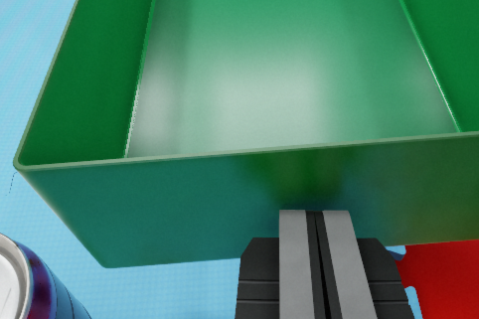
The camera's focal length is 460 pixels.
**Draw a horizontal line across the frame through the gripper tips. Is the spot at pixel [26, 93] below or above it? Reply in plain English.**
In the frame, the spot at pixel [26, 93] is above the gripper tips.

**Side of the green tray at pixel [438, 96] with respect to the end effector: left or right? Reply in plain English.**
In the photo, the green tray at pixel [438, 96] is found to the right of the gripper.

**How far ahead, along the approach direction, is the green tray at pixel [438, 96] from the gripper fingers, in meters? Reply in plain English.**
Counting only the direction the gripper points, the green tray at pixel [438, 96] is ahead of the jaw tips by 0.066 meters.

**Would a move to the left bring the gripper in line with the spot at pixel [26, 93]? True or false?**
True.

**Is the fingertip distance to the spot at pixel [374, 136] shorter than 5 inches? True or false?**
True.

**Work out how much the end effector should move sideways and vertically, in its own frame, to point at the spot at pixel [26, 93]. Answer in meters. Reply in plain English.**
In the gripper's own frame, pointing the fingers straight at the spot at pixel [26, 93] calls for a shift of 0.214 meters to the left and 0.095 meters down.

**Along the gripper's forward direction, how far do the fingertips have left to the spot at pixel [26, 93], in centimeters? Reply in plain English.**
Projected onto the approach axis, the distance from the fingertips to the spot at pixel [26, 93] comes to 28.7 centimeters.

